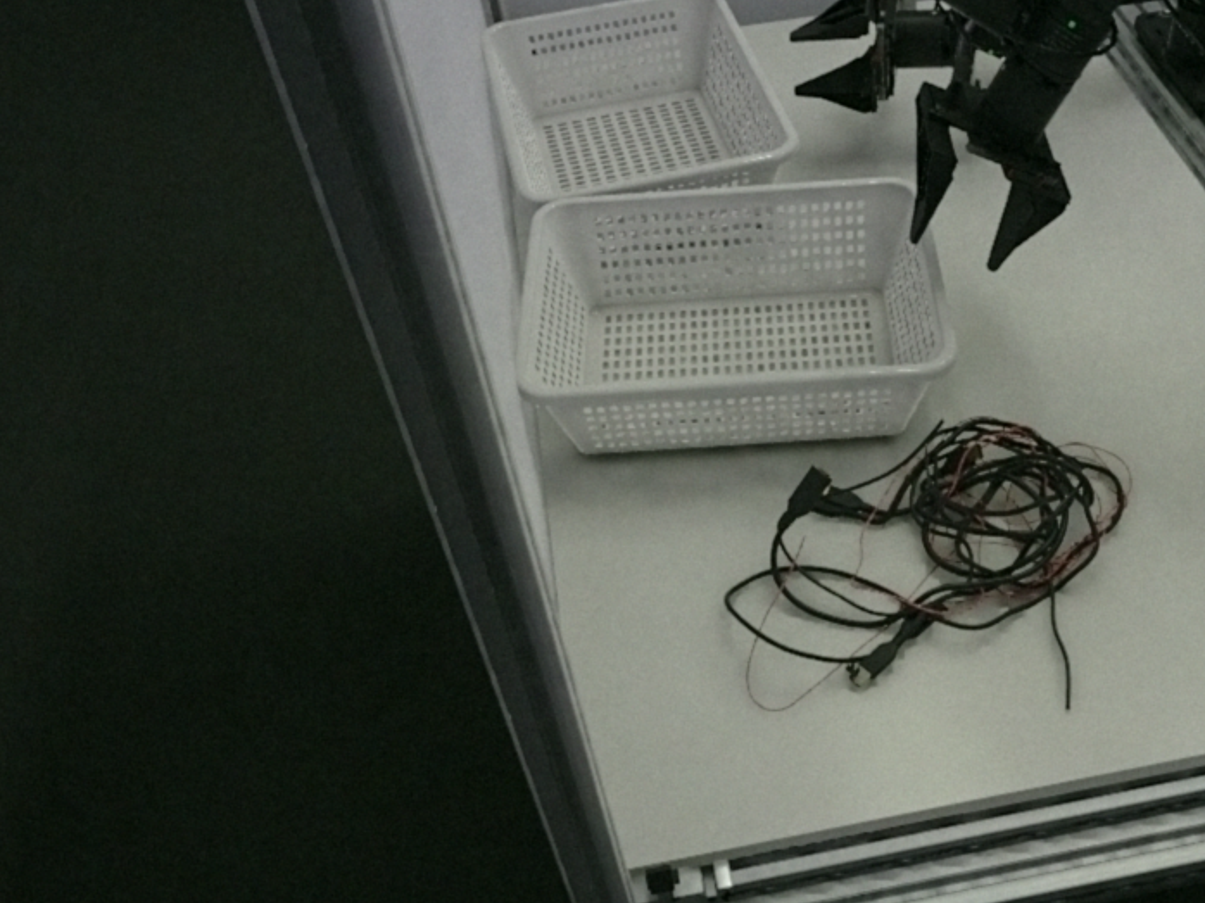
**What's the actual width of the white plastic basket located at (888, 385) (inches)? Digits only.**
14.0

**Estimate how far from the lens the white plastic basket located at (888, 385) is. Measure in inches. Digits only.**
40.3

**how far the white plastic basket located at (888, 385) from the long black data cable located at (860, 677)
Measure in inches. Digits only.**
9.7

